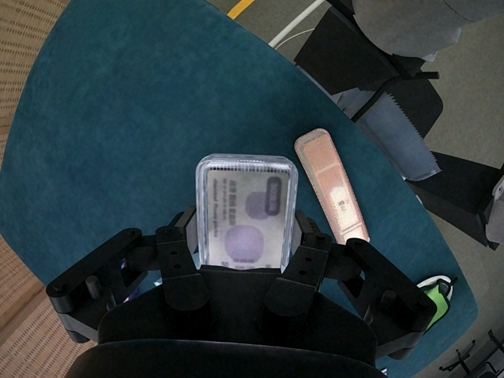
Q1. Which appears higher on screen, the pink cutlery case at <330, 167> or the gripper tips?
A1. the pink cutlery case at <330, 167>

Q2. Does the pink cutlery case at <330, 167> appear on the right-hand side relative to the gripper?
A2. yes

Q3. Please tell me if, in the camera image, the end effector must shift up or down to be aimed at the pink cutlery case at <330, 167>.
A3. up

